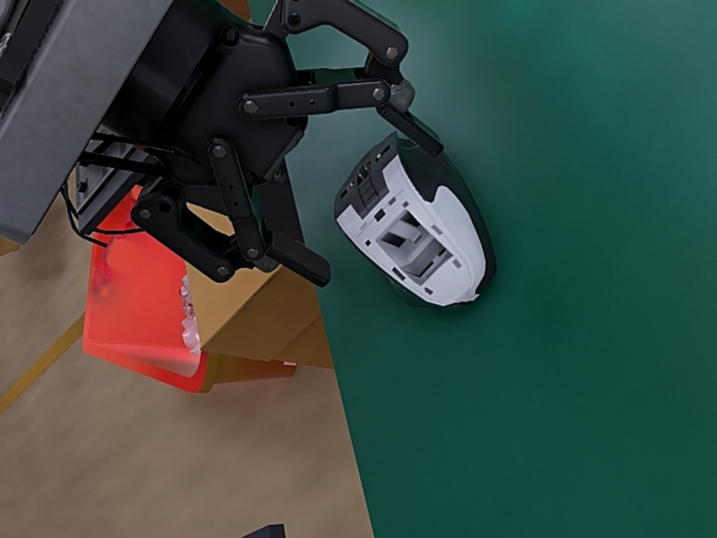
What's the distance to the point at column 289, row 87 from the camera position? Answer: It's about 27.7cm away.
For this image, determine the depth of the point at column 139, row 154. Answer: Its depth is about 63.4cm.
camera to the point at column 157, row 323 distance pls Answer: That's 185.2cm.
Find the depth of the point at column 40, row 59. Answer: Depth: 18.7cm.
